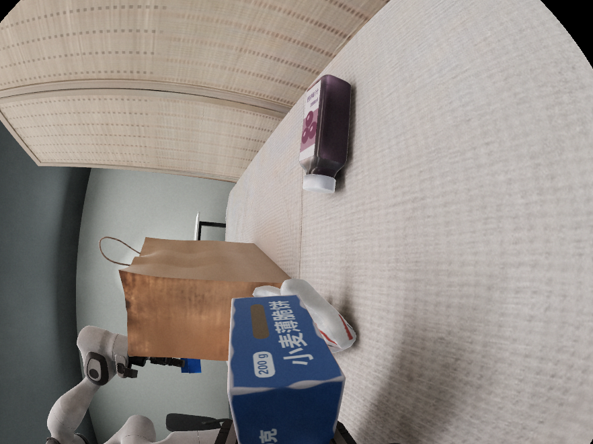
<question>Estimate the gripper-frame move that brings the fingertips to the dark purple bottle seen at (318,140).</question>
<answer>right: 1.7 inches, up: 9.9 inches, forward: 5.2 inches</answer>
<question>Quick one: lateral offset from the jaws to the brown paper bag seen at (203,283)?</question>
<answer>left: 4.5 inches</answer>
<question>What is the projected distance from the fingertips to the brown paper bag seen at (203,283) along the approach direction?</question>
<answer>8.6 inches</answer>
